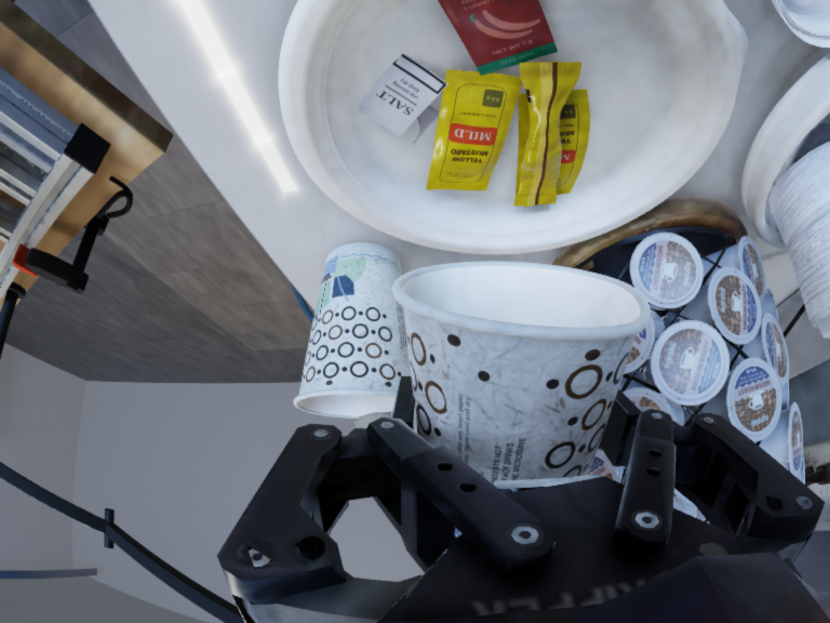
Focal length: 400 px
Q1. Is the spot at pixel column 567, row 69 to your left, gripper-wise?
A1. No.

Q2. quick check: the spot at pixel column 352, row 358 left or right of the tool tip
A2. Left.

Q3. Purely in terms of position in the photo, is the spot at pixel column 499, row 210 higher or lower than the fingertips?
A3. Higher.

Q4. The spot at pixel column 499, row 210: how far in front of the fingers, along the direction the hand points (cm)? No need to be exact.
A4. 11 cm.

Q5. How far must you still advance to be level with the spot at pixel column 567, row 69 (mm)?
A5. 15 mm.

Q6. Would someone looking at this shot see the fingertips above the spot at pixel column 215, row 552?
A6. Yes.

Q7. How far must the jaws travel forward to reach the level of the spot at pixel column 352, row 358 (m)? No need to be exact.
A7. 0.07 m.

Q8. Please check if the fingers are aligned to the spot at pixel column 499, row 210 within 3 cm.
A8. No.

